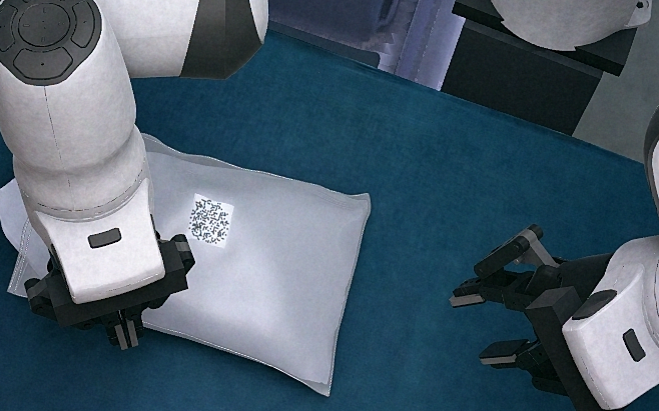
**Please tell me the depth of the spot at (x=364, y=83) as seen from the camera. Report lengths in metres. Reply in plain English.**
Approximately 1.50 metres.

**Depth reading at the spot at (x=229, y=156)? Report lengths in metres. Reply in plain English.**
It's roughly 1.45 metres from the lens.

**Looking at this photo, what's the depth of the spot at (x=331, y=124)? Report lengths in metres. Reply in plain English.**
1.48 metres or so.

